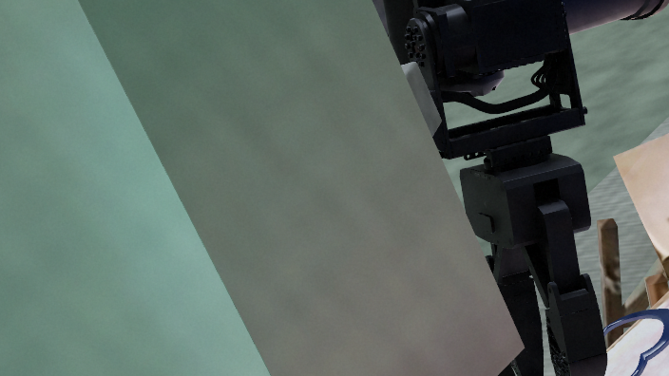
Estimate the real-world distance between point (151,127) and point (155,47). Answer: 25 mm
How much is the distance from point (347,63) to point (309,199)? Answer: 52 mm
Depth to point (309,199), please. Answer: 488 mm
Could you estimate how far point (424,271) is from the camera? Answer: 523 mm
What's the camera's distance to point (155,47)? Answer: 448 mm
Guess how far point (10,240) is from the lens. Answer: 412 mm
How far from the camera would you say point (151,127) is? Answer: 446 mm
